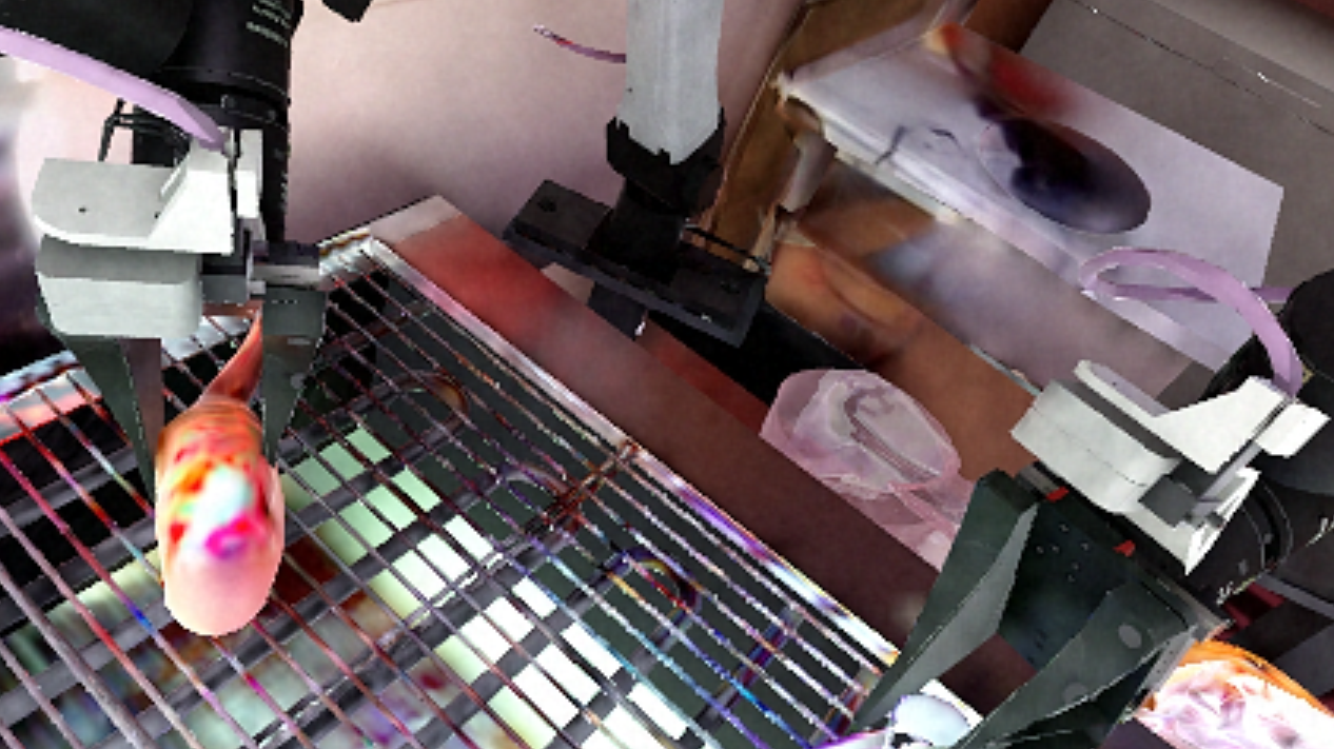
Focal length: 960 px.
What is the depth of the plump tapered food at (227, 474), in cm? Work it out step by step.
Physical size ≈ 4.8 cm
Edge pixels: (155, 474), (277, 474)
Size in pixels = 277 - 155 = 122 px
Depth = focal length · physical size / size in pixels = 960 · 4.8 / 122 = 37.8 cm
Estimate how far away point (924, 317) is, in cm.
153.7
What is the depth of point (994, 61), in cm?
179.3
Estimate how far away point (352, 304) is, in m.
0.633
